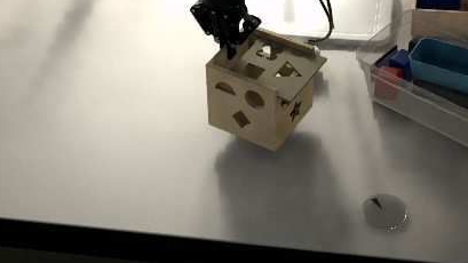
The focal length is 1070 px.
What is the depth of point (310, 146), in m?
1.895
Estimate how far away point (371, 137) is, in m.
1.901
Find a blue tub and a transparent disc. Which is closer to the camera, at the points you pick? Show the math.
Blue tub: at (428, 53), depth ≈ 199.4 cm
Transparent disc: at (387, 207), depth ≈ 176.3 cm
Depths: 176.3 < 199.4
Closer: transparent disc
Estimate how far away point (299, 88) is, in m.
1.781
